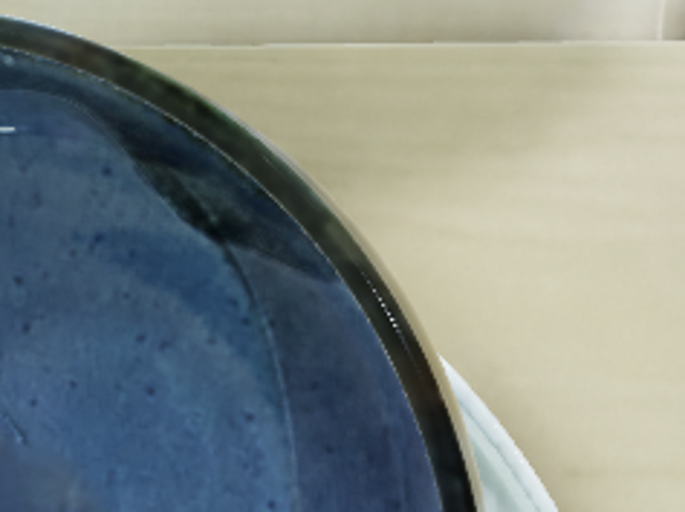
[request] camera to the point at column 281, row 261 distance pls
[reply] 18.0 cm
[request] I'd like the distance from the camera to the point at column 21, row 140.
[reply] 19.0 cm
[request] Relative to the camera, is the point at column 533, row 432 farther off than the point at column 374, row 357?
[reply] yep
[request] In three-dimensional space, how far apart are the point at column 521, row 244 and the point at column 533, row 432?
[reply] 3.7 cm
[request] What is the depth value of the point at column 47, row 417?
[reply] 21.9 cm
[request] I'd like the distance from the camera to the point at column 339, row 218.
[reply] 14.2 cm
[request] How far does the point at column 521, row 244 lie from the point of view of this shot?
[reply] 20.3 cm
